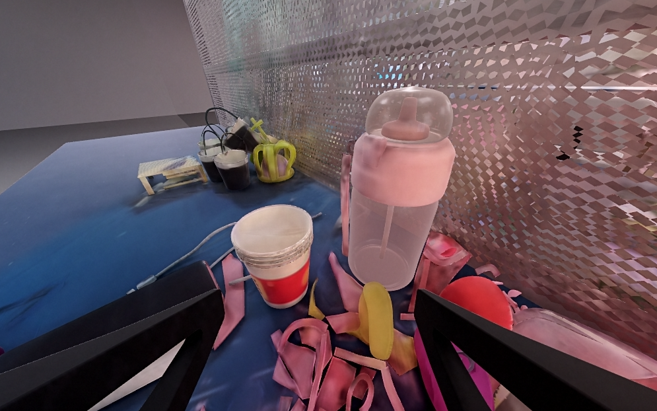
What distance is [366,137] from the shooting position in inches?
5.93

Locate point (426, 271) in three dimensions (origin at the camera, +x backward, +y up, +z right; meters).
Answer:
(-0.210, -0.070, 0.106)

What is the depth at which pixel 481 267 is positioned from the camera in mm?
195

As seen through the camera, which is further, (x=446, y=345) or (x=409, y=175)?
(x=409, y=175)

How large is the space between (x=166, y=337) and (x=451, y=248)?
273 mm

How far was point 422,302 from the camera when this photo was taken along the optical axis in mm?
78

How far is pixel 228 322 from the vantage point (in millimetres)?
196

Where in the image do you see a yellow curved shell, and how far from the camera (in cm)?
[381, 328], 15.8 cm

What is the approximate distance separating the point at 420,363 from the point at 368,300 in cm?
6.1

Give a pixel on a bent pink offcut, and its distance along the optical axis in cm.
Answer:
(233, 269), 25.3 cm

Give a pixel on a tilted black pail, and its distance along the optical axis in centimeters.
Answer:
(249,135), 44.4 centimeters

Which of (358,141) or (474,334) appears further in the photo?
(358,141)

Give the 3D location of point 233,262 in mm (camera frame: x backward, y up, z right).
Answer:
(-263, -75, -128)

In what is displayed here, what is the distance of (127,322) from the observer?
18.0 cm

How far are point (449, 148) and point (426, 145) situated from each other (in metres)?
0.019

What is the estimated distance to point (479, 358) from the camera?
50 millimetres

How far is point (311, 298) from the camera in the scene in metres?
0.209

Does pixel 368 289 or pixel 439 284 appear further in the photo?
pixel 439 284

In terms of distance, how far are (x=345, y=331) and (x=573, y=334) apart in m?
0.167

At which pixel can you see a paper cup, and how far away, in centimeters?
[288, 230], 22.7 centimeters

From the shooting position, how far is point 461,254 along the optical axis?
0.216 meters
